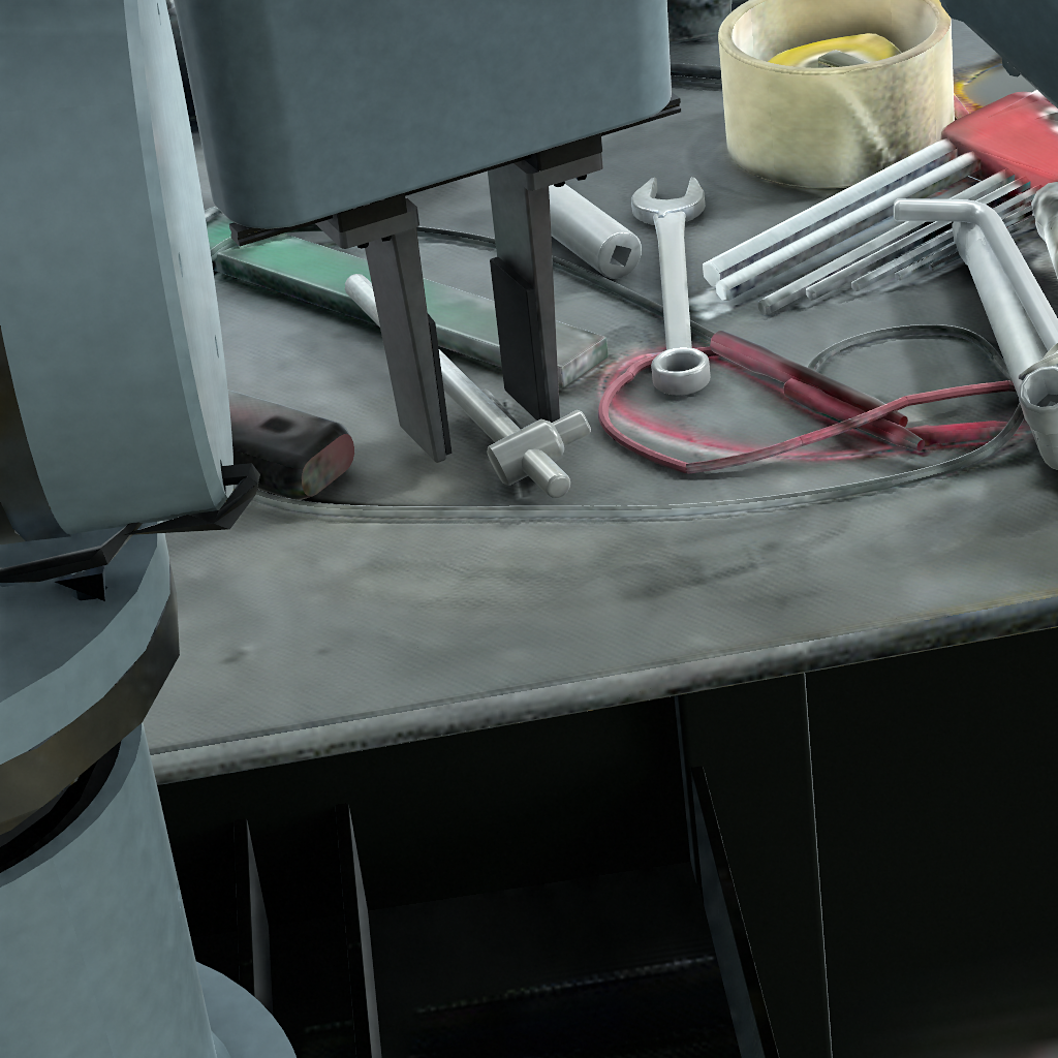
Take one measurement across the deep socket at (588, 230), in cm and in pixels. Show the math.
Physical size ≈ 1.9 cm
Opposite edges: (573, 252), (603, 211)
Apparent size = √((603 - 573)² + (252 - 211)²) = 51 px
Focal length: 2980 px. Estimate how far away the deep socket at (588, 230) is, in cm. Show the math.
Depth = focal length · physical size / apparent size = 2980 · 1.9 / 51 = 111.0 cm
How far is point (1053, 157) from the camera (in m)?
1.113
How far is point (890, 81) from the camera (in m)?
1.127
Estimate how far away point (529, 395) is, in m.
1.009
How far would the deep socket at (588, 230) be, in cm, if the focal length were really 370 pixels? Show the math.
Depth = focal length · physical size / apparent size = 370 · 1.9 / 51 = 13.8 cm
